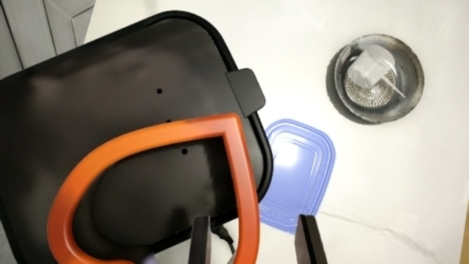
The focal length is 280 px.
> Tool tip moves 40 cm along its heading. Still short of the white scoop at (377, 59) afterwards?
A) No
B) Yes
A)
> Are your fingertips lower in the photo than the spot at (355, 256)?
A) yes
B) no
B)
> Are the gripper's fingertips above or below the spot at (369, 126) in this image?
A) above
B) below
B)
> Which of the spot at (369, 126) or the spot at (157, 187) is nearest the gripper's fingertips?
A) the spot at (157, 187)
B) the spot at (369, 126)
A)
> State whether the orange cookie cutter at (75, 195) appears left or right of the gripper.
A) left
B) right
A)
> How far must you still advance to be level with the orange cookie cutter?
1.2 cm
